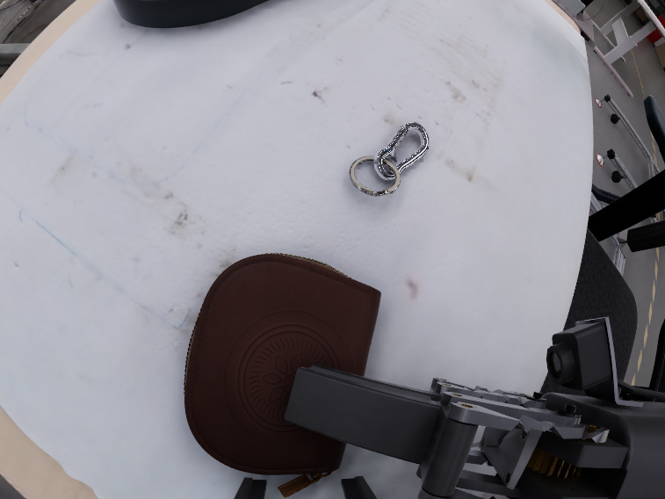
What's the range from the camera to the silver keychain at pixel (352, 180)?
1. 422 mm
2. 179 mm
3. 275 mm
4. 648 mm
2
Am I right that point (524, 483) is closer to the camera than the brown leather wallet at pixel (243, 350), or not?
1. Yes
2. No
1
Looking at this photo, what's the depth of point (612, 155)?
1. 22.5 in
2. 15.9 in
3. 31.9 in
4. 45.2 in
4
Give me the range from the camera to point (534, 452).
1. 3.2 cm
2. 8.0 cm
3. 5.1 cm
2
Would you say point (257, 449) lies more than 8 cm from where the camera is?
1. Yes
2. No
1
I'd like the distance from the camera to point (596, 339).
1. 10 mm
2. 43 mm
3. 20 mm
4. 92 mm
4
